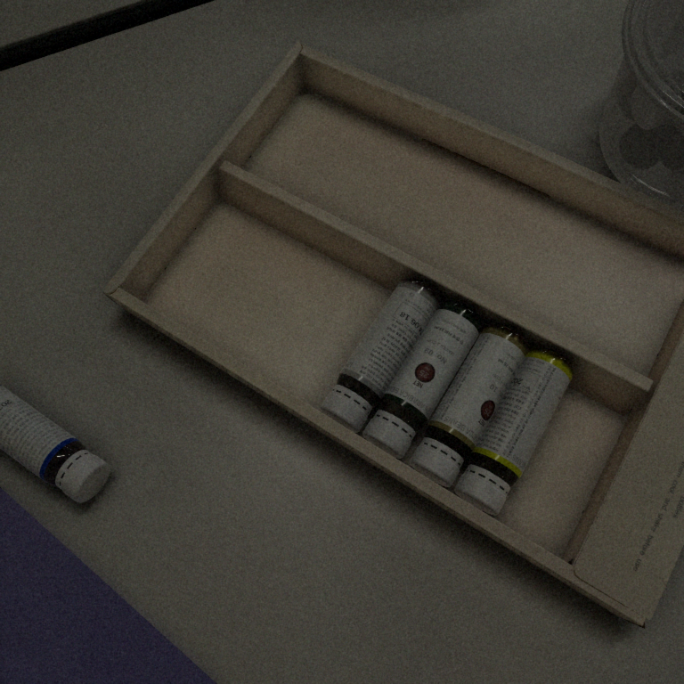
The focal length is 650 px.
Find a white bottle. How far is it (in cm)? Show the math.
Location: (472, 395)
Edge pixels: (446, 445), (513, 328)
Apparent span = sqrt((513 - 446)^2 + (445 - 328)^2) = 135 px
Real span: about 6.4 cm
Depth = focal length * real span / apparent span = 650 * 6.4 / 135 = 30.8 cm
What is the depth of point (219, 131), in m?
0.38
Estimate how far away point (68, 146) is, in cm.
38.7
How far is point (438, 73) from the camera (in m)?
0.39
